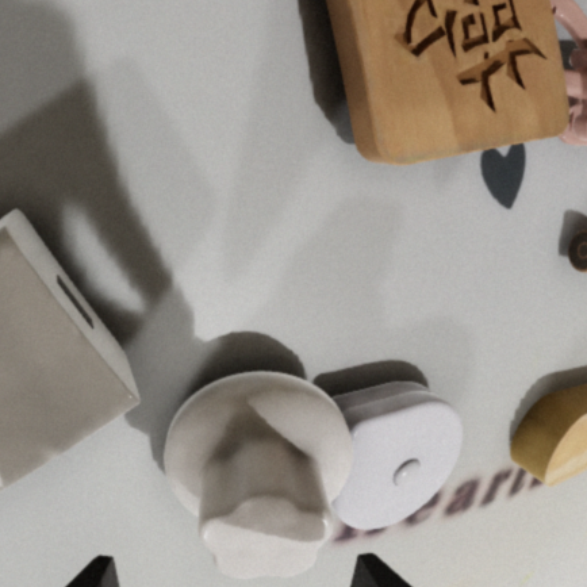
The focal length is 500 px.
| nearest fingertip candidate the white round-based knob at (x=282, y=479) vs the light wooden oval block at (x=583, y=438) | the white round-based knob |
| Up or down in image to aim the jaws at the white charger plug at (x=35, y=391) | up |
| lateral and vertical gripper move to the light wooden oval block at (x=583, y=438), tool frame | 157 mm to the right; 40 mm down |
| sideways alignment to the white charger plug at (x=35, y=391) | 37 mm to the left |
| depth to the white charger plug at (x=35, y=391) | 85 mm |
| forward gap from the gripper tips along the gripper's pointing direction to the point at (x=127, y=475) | 43 mm |
